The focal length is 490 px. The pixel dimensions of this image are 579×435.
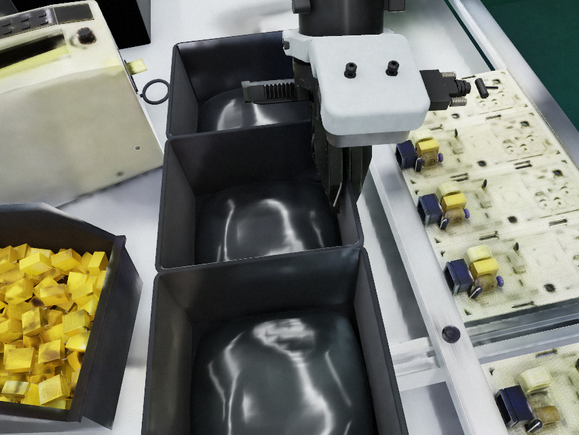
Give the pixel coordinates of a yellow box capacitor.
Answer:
[26, 287]

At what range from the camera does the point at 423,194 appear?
42.3cm

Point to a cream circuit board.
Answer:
(482, 206)

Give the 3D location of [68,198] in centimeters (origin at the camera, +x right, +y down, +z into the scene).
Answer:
(-23.7, -2.1, 53.6)

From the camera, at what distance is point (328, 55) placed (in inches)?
9.12

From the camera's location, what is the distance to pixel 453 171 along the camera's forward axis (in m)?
0.435

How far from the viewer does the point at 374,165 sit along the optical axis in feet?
1.471

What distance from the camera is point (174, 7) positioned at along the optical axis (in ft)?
2.492

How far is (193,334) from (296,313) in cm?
7.2

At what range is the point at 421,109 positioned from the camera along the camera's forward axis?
0.710 feet

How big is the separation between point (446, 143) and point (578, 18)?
66.79 inches

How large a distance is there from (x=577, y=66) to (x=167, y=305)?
1.744 metres

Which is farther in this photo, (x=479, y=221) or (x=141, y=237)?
(x=141, y=237)

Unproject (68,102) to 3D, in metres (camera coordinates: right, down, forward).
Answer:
(-0.202, -0.105, 0.456)

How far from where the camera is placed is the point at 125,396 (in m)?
0.413

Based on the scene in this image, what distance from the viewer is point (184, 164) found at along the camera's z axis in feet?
1.211

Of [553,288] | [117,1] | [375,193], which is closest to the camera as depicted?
[553,288]

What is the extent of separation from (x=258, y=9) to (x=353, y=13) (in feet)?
1.718

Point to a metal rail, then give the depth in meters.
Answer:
(478, 398), 0.320 meters

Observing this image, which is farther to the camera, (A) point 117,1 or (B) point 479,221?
(A) point 117,1
